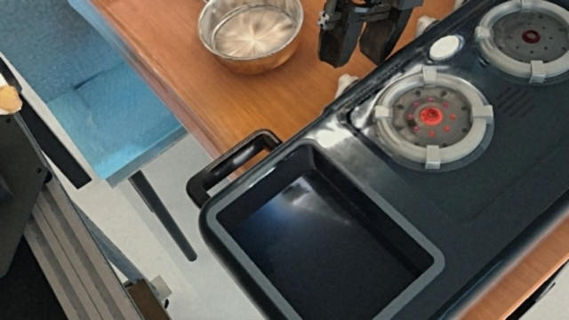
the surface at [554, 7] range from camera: 46.5 centimetres.
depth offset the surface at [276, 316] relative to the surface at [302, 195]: -7.5 centimetres.
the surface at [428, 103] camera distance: 43.7 centimetres.
